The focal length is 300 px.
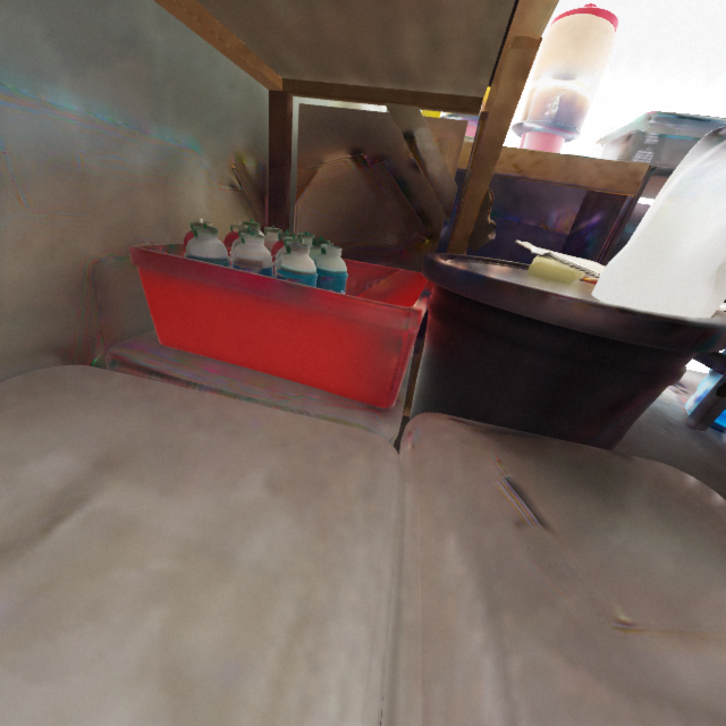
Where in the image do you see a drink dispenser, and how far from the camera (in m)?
(560, 87), 1.144 m

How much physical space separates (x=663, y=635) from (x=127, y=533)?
430 mm

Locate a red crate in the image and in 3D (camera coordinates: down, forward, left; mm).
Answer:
(382, 330), at (-42, 382, -26)

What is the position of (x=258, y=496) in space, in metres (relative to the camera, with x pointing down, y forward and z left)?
(0.129, 0.286, 0.101)

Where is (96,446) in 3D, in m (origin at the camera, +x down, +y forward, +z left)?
(0.087, 0.310, 0.279)

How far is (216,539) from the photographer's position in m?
0.245

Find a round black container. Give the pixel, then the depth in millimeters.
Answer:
(522, 289), 391 millimeters

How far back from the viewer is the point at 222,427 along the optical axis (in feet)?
1.182

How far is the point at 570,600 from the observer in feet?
0.797

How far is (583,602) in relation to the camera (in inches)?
9.56

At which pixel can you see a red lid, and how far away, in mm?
(601,13), 1053 mm

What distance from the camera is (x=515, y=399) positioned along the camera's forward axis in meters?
0.467

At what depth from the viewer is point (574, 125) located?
1204 mm

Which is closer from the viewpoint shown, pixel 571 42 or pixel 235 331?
pixel 235 331

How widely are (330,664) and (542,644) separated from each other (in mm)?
153

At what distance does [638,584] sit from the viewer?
263 millimetres

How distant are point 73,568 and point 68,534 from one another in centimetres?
3.2

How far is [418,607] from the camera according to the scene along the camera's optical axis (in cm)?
22.4

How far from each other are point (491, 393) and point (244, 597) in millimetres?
420

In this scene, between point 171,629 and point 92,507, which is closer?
point 171,629

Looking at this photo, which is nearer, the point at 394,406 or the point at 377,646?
the point at 377,646
